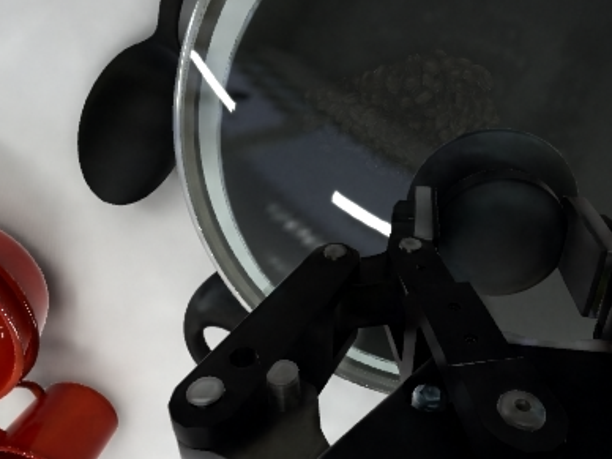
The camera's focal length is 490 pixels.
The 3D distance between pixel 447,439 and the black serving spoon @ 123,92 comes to 329 mm.
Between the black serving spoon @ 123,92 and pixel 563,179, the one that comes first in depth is pixel 563,179.
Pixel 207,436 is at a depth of 77 mm.
